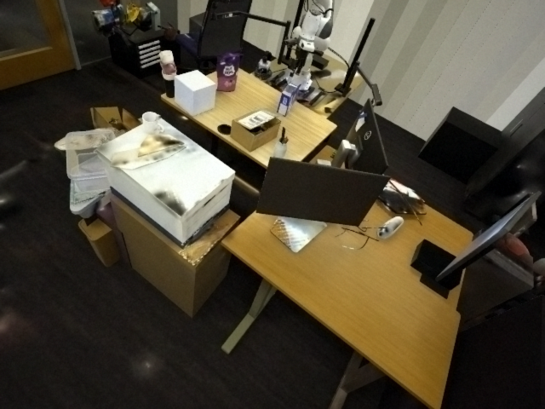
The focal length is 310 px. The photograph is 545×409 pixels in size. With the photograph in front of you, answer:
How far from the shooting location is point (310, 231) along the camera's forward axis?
5.066ft

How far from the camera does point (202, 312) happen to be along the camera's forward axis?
1.925 metres

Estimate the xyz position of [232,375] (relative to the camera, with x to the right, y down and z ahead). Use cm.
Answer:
(-23.1, 97.4, 174.3)

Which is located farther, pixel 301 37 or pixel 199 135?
pixel 199 135

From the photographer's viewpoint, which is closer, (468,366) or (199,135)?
(468,366)

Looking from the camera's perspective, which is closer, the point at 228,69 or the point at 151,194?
the point at 151,194

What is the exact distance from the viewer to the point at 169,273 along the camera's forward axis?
1644 millimetres

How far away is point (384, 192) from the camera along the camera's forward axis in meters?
1.863

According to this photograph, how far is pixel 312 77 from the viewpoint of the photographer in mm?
2505

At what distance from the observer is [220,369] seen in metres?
1.749

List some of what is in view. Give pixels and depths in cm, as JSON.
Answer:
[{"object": "blue box", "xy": [287, 104], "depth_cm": 189.2}, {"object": "brown cardboard box", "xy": [261, 118], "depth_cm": 168.1}, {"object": "monitor", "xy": [315, 204], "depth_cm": 141.4}, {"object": "white cube box", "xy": [192, 93], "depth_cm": 164.2}, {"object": "purple snack bag", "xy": [228, 59], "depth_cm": 185.8}]

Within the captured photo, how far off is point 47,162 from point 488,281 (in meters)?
3.121

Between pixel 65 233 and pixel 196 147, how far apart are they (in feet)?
4.253

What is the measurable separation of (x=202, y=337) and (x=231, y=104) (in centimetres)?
143.7

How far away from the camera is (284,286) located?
1332 mm

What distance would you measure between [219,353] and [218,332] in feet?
0.381

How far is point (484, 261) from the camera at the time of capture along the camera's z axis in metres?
1.650

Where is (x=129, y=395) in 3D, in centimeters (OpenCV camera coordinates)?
(-74.2, 98.9, 158.1)
